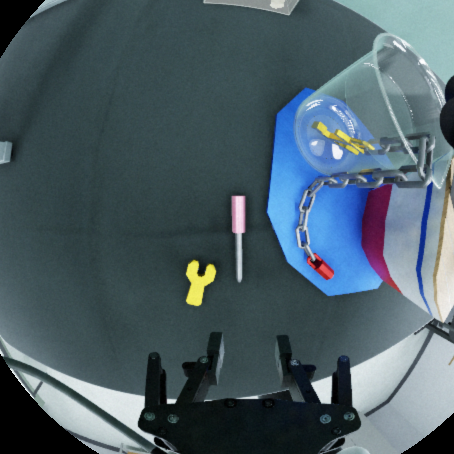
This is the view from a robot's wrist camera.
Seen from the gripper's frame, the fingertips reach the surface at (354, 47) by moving 6.0 in right, 12.3 in up and 4.6 in forward.
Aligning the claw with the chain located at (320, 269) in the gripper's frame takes 2.7 in right and 0.9 in up.
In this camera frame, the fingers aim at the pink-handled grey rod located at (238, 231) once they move up.
